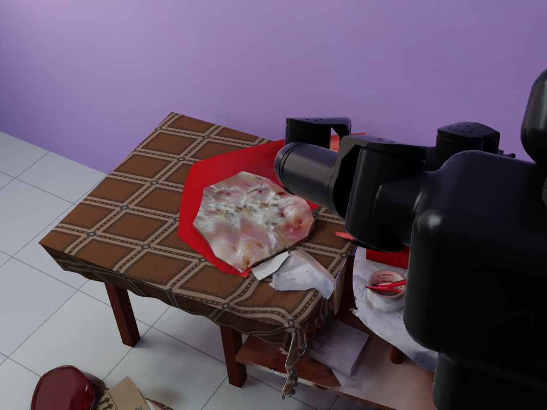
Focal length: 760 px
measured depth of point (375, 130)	6.6ft
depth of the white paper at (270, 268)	5.7ft
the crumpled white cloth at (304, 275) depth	5.6ft
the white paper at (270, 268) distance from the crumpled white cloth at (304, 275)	0.3ft
